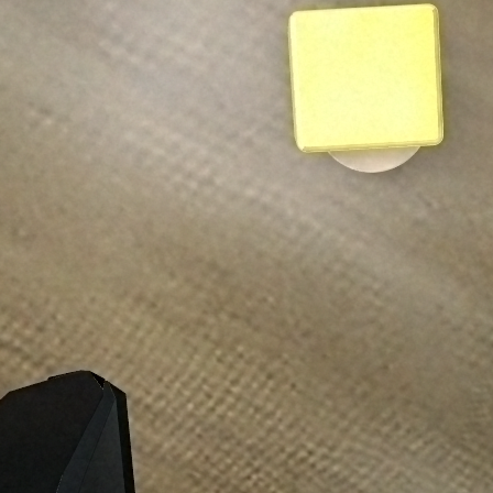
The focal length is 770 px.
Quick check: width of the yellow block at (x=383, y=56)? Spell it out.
Three centimetres
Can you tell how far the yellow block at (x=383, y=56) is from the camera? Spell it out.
Sixteen centimetres
